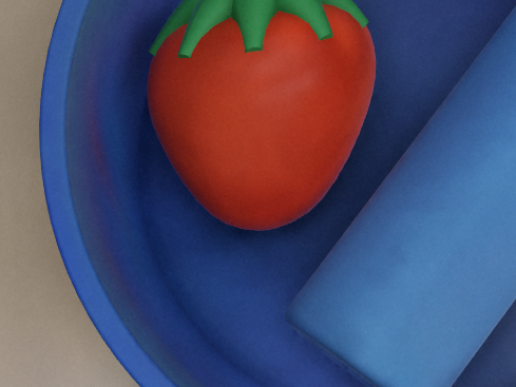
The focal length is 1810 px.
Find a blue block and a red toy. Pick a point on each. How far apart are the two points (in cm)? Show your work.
Blue block: pixel (385, 322), depth ≈ 29.2 cm
Red toy: pixel (265, 96), depth ≈ 29.4 cm
Offset across the image ≈ 4.1 cm
Depth offset = 29.4 - 29.2 = 0.2 cm
Distance = √(offset across the image² + depth offset²) = √(4.1² + 0.2²) = 4.1 cm
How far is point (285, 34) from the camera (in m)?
0.29
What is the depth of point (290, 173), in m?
0.30
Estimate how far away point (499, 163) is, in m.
0.30
